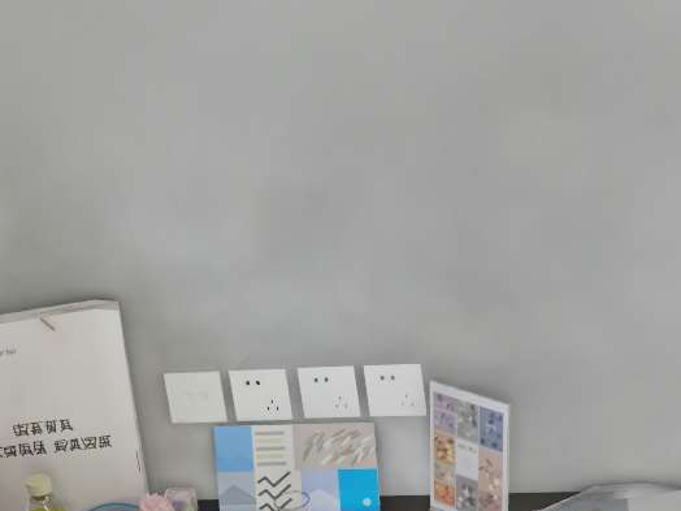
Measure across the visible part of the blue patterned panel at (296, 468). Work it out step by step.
Actual size ≈ 24.7 cm
Edge pixels: (217, 470), (376, 466)
Apparent size = √((376 - 217)² + (470 - 466)²) = 159 px
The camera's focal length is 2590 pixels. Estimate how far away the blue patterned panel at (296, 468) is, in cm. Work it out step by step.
Depth = focal length × actual size / apparent size = 2590 × 24.7 / 159 = 402.3 cm
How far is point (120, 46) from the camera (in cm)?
364.5
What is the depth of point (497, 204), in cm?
368.6
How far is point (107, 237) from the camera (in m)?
3.798
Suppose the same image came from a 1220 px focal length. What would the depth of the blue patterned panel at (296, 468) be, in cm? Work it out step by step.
Depth = focal length × actual size / apparent size = 1220 × 24.7 / 159 = 189.5 cm
